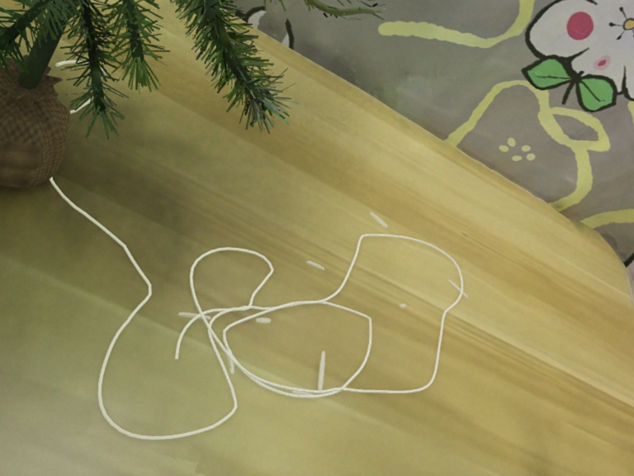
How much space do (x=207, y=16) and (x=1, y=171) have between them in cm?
19.2

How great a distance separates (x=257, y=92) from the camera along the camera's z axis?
34.9cm

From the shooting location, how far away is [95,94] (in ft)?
1.260

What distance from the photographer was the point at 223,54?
0.346 metres

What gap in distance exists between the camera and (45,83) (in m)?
0.434

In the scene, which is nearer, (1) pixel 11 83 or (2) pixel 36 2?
(2) pixel 36 2

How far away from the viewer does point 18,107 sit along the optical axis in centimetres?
43.0

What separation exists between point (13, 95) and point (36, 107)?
0.024m

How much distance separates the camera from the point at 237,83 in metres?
0.349

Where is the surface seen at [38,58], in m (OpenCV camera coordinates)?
(-0.171, -0.110, 0.416)

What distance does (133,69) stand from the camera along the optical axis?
34.2 centimetres

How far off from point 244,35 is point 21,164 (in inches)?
6.80

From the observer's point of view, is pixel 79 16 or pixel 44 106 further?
pixel 44 106

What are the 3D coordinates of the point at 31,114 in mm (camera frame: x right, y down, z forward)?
(-182, -79, 433)

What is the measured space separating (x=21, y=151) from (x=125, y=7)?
0.142 metres

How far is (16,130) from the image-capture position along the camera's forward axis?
1.408ft

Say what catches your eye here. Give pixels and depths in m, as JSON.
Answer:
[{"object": "thin white string", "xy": [124, 245], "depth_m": 0.474}, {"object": "small green artificial tree", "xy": [21, 102], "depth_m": 0.431}]
